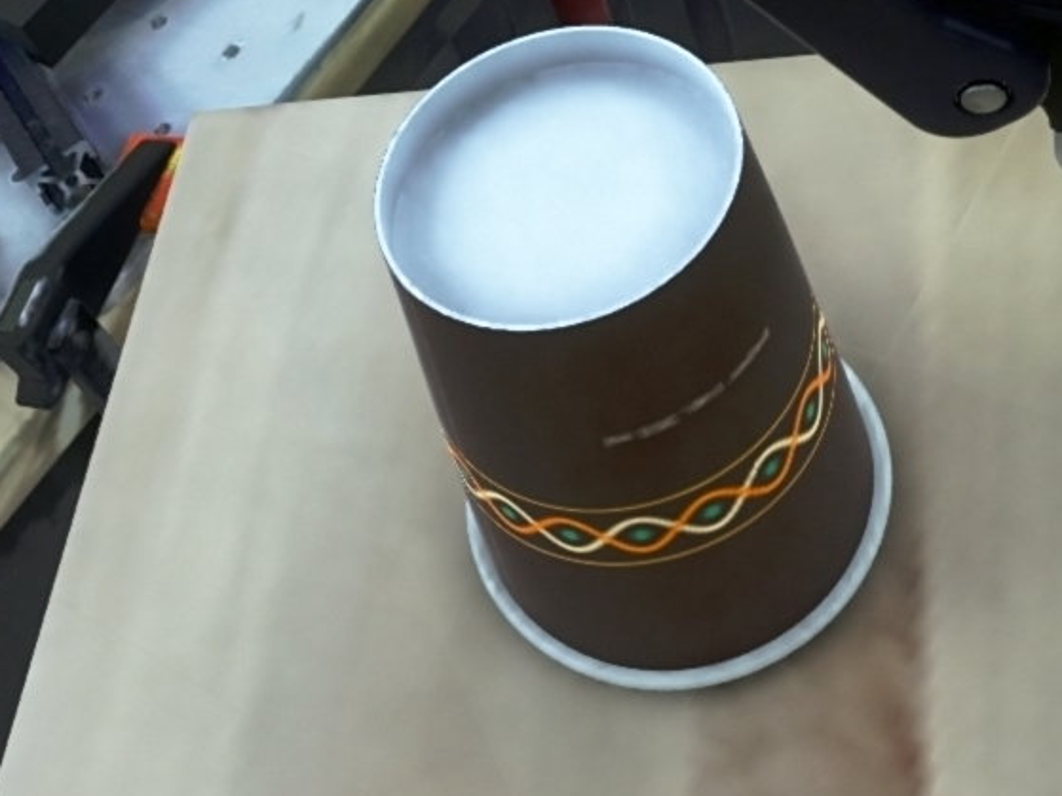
[request] Grasp planning: width of the cup?
[reply] Approx. 0.068 m.
[request] Need the cup's length.
[reply] Approx. 0.130 m.
